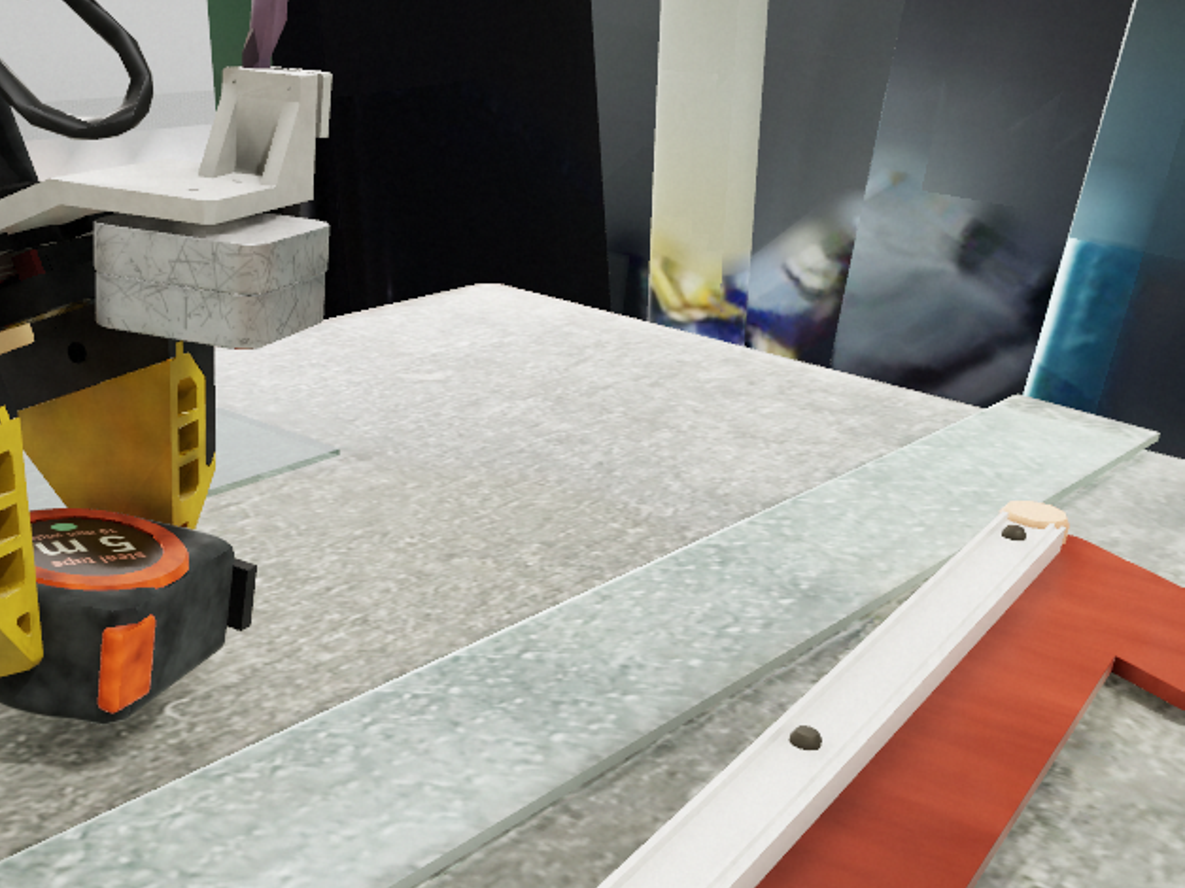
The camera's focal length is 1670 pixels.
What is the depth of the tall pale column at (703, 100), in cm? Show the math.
Actual span ≈ 12.8 cm
Endpoints: (657, 98), (761, 104)
Span in the image = √((761 - 657)² + (104 - 98)²) = 104 px
Distance from the camera = focal length × actual span / span in the image = 1670 × 12.8 / 104 = 205.5 cm
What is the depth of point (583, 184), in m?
2.00
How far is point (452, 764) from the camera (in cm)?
43.1
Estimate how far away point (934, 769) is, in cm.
43.7
